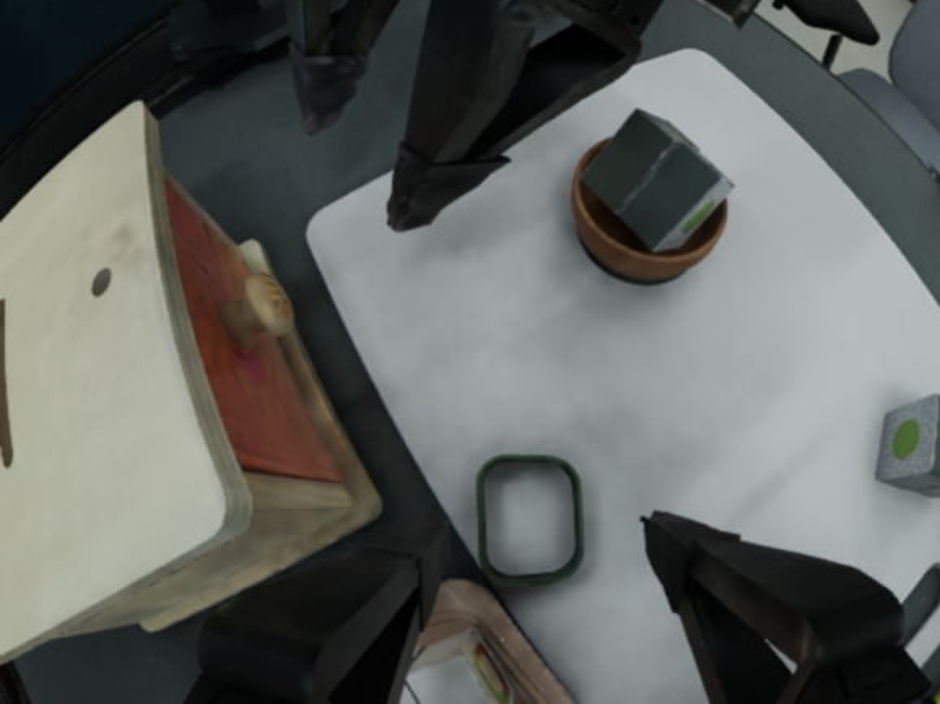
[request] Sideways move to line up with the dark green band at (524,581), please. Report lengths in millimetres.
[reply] Left by 6 millimetres.
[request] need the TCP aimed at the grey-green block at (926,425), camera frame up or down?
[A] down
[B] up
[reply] [B] up
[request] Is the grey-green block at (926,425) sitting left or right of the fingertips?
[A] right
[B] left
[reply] [A] right
